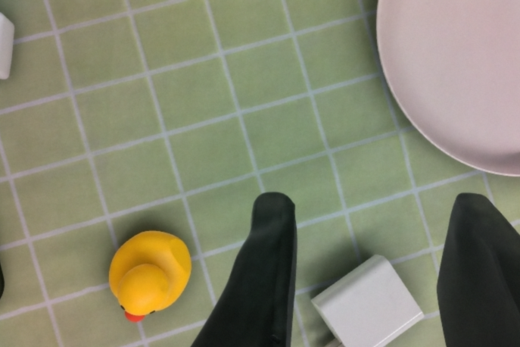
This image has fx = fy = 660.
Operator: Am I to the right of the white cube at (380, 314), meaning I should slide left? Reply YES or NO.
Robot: NO.
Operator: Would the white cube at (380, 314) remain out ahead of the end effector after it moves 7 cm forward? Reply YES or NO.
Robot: YES.
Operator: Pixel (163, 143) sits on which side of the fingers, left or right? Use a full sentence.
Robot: Aligning the TCP with pixel (163, 143) requires a shift to the left.
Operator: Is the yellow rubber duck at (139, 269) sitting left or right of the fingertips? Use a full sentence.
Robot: Compared with the jaws, the yellow rubber duck at (139, 269) is off to the left.
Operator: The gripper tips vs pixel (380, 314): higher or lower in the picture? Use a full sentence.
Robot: In the picture, the gripper tips appear higher than pixel (380, 314).
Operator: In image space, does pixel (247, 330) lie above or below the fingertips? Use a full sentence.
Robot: In the picture, pixel (247, 330) is below the fingertips.
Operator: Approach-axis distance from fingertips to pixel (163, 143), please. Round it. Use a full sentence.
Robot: Ignoring sideways offset, pixel (163, 143) is ahead of the fingertips along the tool axis by 25 cm.
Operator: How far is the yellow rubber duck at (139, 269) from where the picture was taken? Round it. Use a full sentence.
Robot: The distance between the lens and the yellow rubber duck at (139, 269) is 37 cm.
